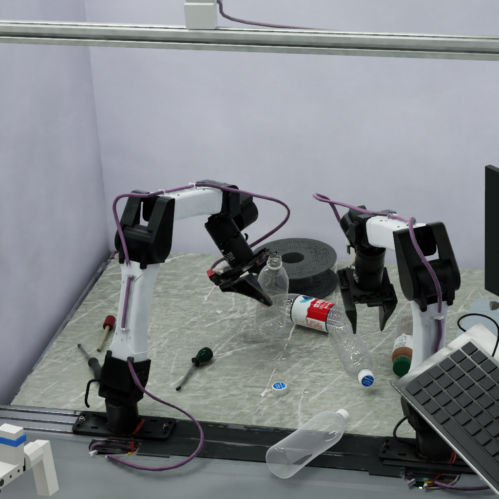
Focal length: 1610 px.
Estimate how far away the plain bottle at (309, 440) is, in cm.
293.6
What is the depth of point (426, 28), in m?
3.453
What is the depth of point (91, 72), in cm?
369.6
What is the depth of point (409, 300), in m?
2.832
